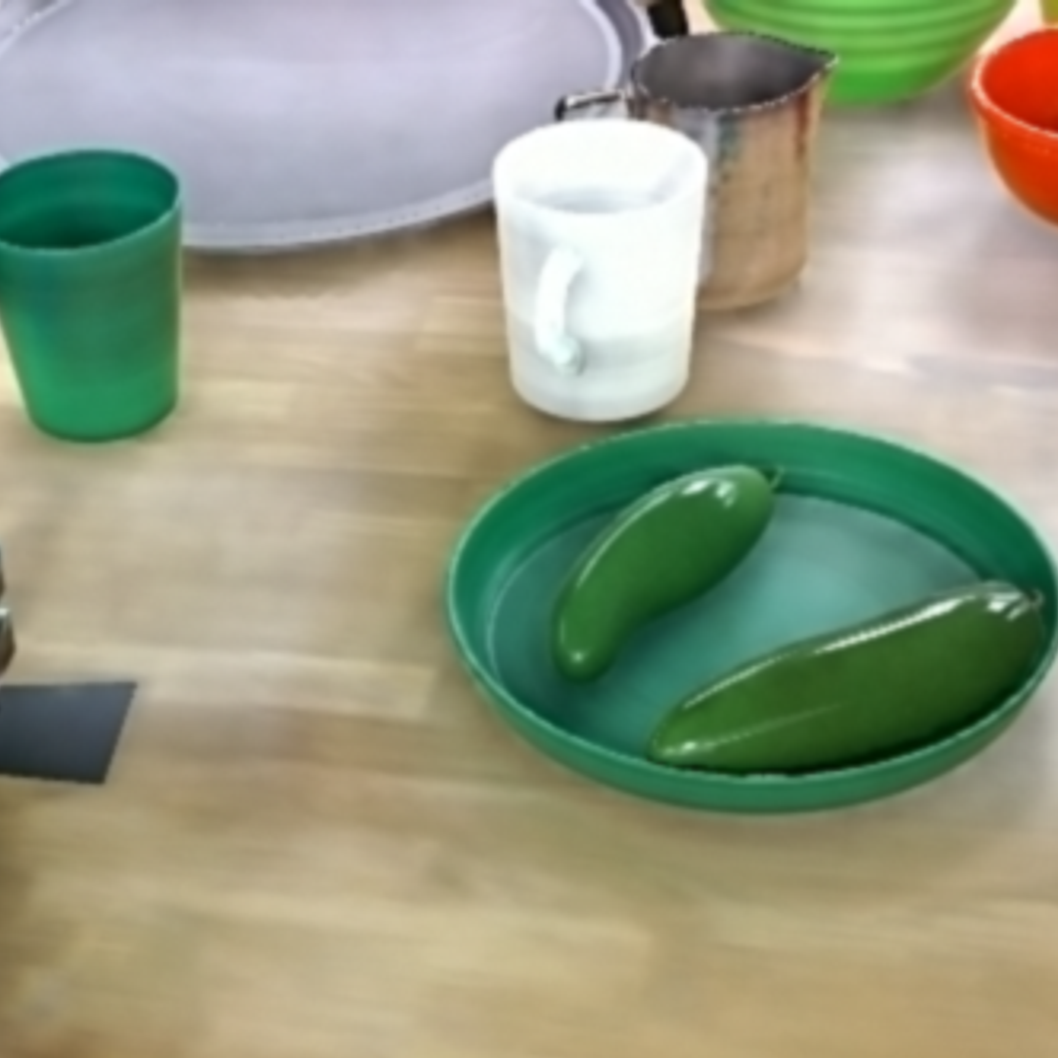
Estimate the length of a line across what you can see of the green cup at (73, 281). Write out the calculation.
True size ~ 10.4 cm
Edge pixels: (73, 150), (73, 442)
Size in pixels = 442 - 150 = 292 px
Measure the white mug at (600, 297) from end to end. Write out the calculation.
True size ~ 10.6 cm
Edge pixels: (600, 118), (600, 419)
Size in pixels = 419 - 118 = 301 px
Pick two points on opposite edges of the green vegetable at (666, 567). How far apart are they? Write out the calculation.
True size ~ 3.6 cm
Edge pixels: (624, 513), (693, 601)
Size in pixels = sqrt((693 - 624)**2 + (601 - 513)**2) = 112 px
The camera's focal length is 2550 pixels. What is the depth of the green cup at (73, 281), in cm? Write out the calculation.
Distance from the camera = focal length * true size / size in pixels = 2550 * 10.4 / 292 = 90.8 cm
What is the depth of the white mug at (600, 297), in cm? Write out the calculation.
Distance from the camera = focal length * true size / size in pixels = 2550 * 10.6 / 301 = 89.8 cm
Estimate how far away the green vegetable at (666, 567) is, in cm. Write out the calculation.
Distance from the camera = focal length * true size / size in pixels = 2550 * 3.6 / 112 = 82.0 cm
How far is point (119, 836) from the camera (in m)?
0.749
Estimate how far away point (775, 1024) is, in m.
0.672
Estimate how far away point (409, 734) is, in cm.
77.6
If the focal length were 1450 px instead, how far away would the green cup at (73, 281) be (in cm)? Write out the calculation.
Distance from the camera = focal length * true size / size in pixels = 1450 * 10.4 / 292 = 51.6 cm
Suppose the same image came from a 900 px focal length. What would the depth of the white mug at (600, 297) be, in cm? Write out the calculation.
Distance from the camera = focal length * true size / size in pixels = 900 * 10.6 / 301 = 31.7 cm
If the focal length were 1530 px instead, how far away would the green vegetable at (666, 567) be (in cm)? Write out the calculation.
Distance from the camera = focal length * true size / size in pixels = 1530 * 3.6 / 112 = 49.2 cm
